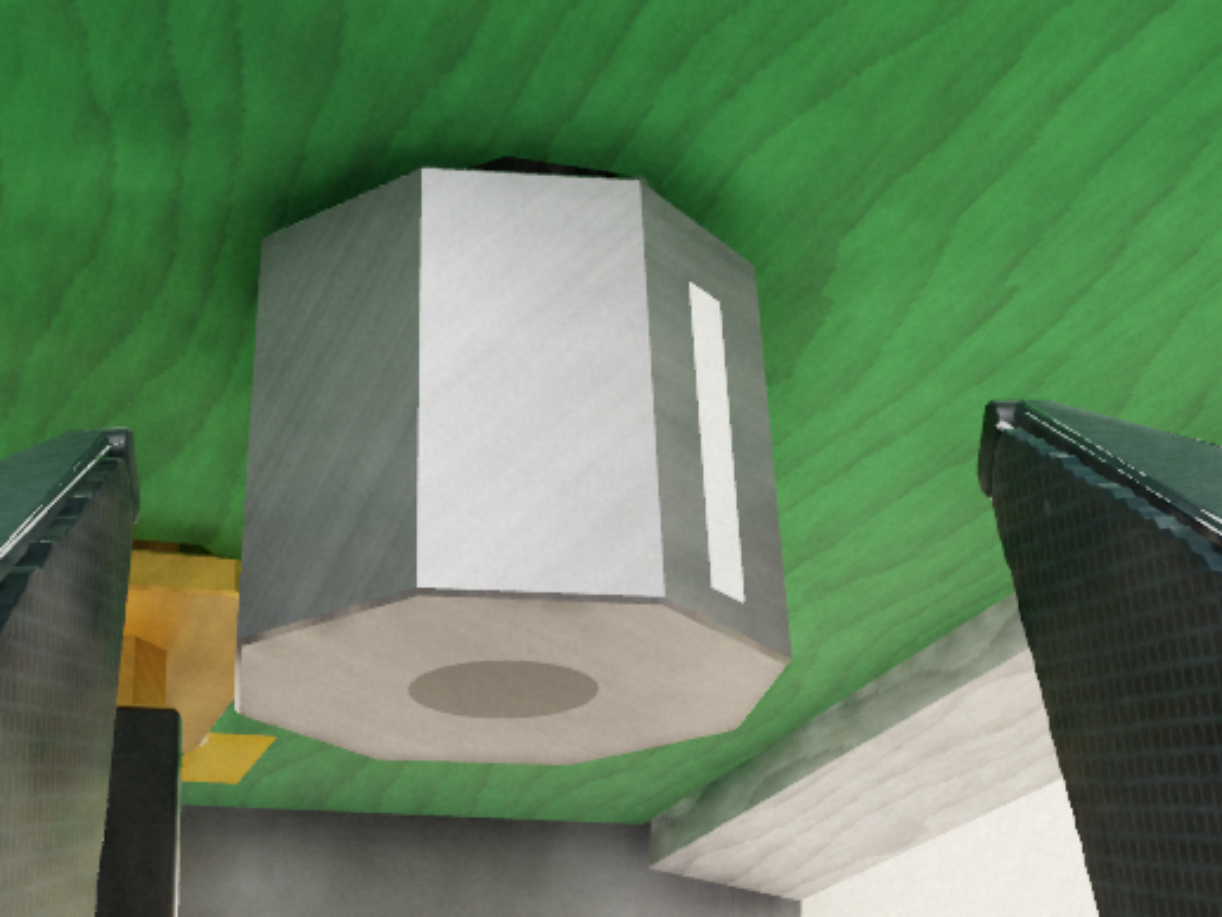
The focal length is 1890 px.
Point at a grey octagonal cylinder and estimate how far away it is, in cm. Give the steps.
Position in the image: (579, 342)
Edges: (248, 456), (773, 480)
Span in pixels = √((773 - 248)² + (480 - 456)²) = 526 px
Real span ≈ 2.8 cm
Depth = focal length × real span / span in pixels = 1890 × 2.8 / 526 = 10.1 cm
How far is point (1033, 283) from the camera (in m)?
0.117
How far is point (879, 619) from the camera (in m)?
0.170
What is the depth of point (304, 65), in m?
0.095
